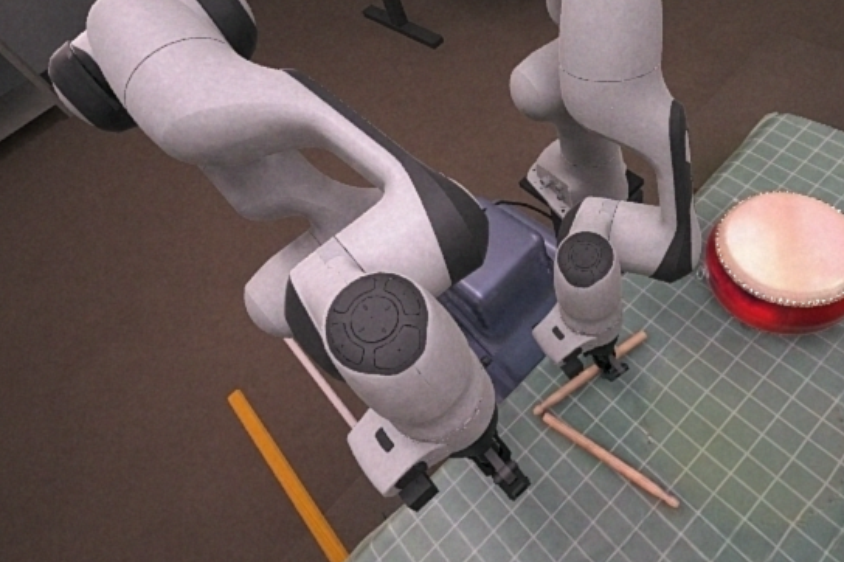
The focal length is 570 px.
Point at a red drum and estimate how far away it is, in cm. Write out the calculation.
Position in the image: (770, 258)
Edges: (761, 332), (812, 197)
Apparent size = sqrt((812 - 761)^2 + (332 - 197)^2) = 144 px
True size ≈ 23.7 cm
Depth = focal length * true size / apparent size = 570 * 23.7 / 144 = 93.8 cm
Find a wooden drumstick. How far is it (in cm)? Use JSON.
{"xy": [613, 463], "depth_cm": 87.1}
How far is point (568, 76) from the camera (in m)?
0.612
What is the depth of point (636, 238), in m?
0.735
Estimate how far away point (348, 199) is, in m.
0.755
